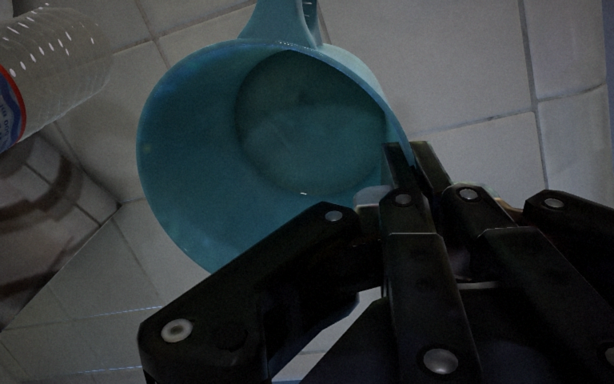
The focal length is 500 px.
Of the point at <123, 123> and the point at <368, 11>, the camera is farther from the point at <123, 123>.
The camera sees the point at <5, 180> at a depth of thirty-five centimetres.
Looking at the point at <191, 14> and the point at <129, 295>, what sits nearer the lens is the point at <191, 14>.
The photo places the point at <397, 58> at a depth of thirty-one centimetres.
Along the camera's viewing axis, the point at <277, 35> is fourteen centimetres out.
